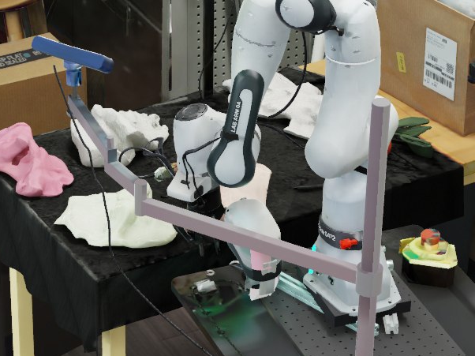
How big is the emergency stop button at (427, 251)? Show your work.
Actual size ≈ 12.3 cm
Edge pixels: (423, 284), (431, 228)
Apparent size = sqrt((431 - 423)^2 + (284 - 228)^2) = 57 px
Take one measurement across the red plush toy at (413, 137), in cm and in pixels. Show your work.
Actual size ≈ 8.3 cm
Edge pixels: (413, 116), (413, 152)
Apparent size = 152 - 116 = 36 px
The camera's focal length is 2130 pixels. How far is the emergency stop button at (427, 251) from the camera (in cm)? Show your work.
Depth = focal length * actual size / apparent size = 2130 * 12.3 / 57 = 459.6 cm
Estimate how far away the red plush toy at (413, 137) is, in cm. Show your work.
Depth = focal length * actual size / apparent size = 2130 * 8.3 / 36 = 491.1 cm
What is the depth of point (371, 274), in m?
3.82
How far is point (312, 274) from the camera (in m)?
4.47
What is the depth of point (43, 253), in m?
4.72
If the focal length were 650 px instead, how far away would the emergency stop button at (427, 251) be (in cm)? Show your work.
Depth = focal length * actual size / apparent size = 650 * 12.3 / 57 = 140.3 cm
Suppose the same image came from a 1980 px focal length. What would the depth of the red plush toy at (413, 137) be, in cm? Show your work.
Depth = focal length * actual size / apparent size = 1980 * 8.3 / 36 = 456.5 cm
